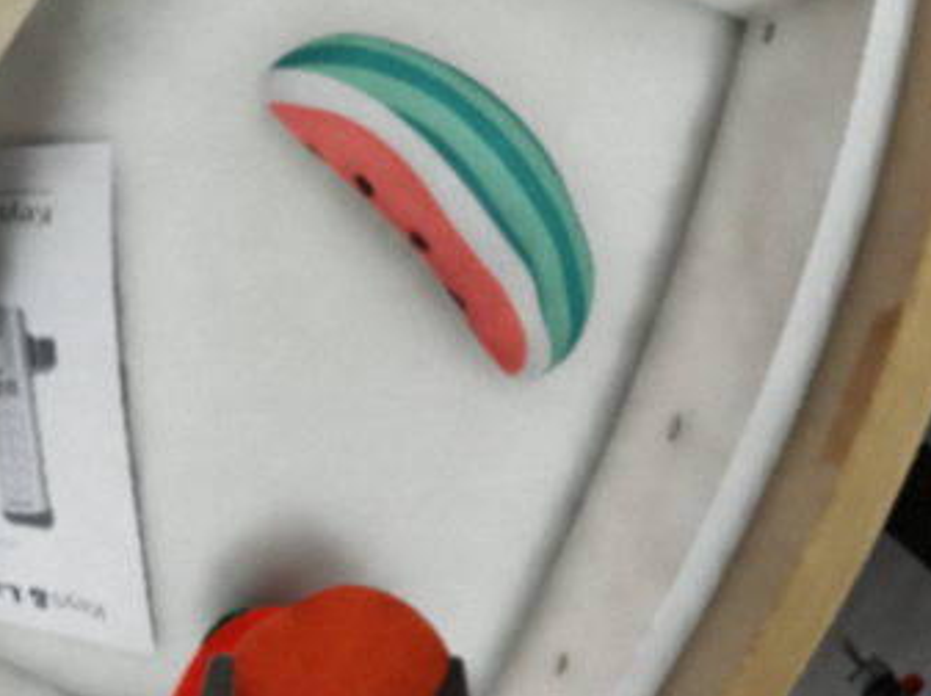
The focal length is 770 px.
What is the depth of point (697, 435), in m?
0.196
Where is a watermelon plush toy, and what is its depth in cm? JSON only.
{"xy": [493, 186], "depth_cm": 20.2}
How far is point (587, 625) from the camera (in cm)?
21.9
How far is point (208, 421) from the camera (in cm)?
27.9
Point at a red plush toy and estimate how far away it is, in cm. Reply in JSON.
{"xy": [313, 694], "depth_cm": 12.1}
